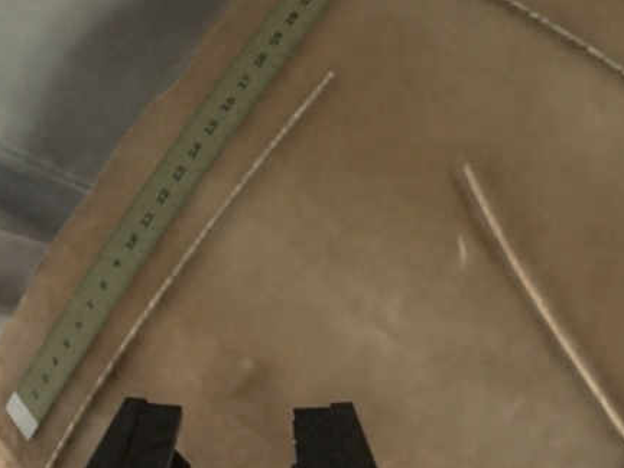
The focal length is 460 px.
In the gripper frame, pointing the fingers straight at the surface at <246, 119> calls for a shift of 0.2 cm to the left and 6.0 cm up.
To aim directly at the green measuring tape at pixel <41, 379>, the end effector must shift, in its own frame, down.
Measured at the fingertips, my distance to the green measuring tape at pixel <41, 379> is 11.4 cm.
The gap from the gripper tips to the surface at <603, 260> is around 11.1 cm.
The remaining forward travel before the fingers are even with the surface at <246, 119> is 8.8 cm.
